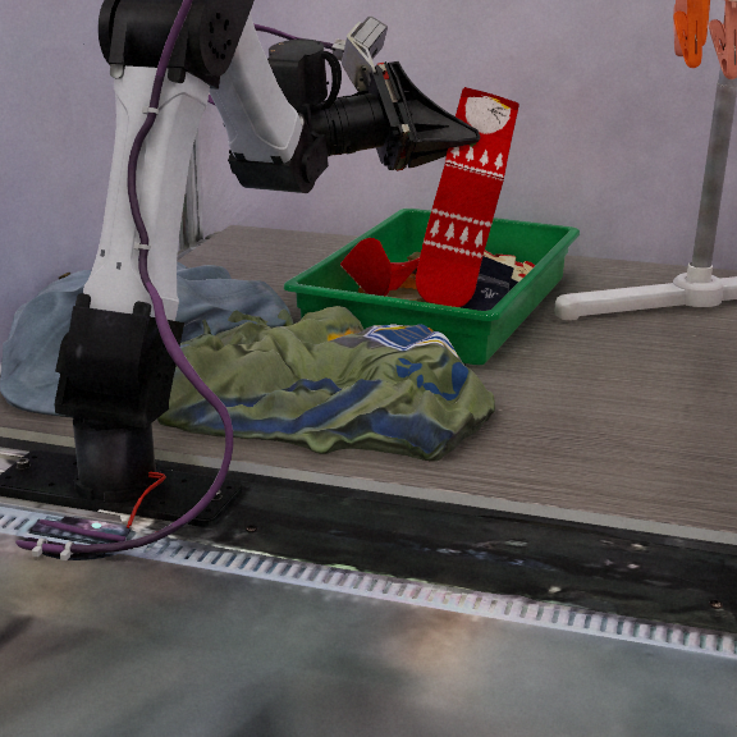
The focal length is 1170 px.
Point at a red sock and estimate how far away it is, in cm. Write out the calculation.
Position in the image: (459, 220)
Edges: (436, 191), (496, 207)
Size in the image = √((496 − 436)² + (207 − 191)²) = 62 px
True size ≈ 6.7 cm
Depth = focal length × true size ÷ size in the image = 1170 × 6.7 ÷ 62 = 126.4 cm
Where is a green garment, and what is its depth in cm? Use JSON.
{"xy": [425, 412], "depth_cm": 104.1}
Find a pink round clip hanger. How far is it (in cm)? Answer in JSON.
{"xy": [686, 35], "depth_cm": 112.1}
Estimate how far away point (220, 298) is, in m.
1.314
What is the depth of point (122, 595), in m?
0.832
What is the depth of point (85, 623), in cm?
80.0
